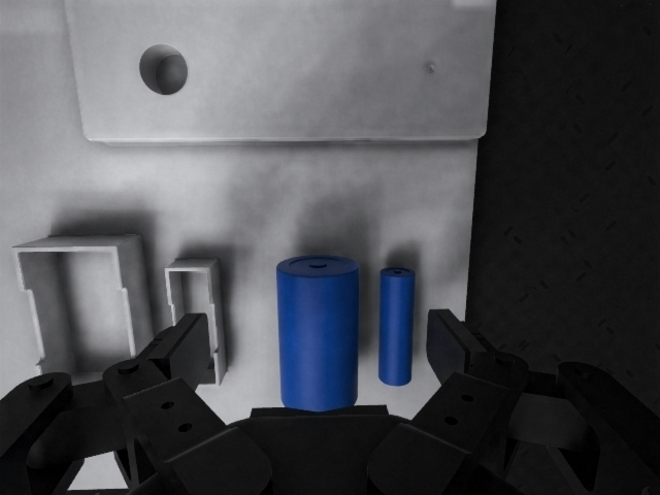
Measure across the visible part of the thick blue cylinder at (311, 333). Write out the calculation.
Physical span ≈ 3.1 cm
Edge pixels: (278, 333), (358, 333)
Span in the image = 358 - 278 = 80 px
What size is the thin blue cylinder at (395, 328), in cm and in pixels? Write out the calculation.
Physical span ≈ 5.2 cm
Edge pixels: (395, 386), (397, 267)
Span in the image = √((397 - 395)² + (386 - 267)²) = 119 px
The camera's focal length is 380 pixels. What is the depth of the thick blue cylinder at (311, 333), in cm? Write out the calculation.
Distance = focal length × physical span / span in the image = 380 × 3.1 / 80 = 14.7 cm
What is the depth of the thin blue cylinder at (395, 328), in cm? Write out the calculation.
Distance = focal length × physical span / span in the image = 380 × 5.2 / 119 = 16.6 cm
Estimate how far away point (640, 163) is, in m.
0.168
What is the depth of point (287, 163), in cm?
15.6
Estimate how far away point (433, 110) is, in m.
0.141
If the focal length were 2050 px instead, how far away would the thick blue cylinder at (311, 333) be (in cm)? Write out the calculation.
Distance = focal length × physical span / span in the image = 2050 × 3.1 / 80 = 79.4 cm
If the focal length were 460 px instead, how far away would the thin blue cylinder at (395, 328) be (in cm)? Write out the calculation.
Distance = focal length × physical span / span in the image = 460 × 5.2 / 119 = 20.1 cm
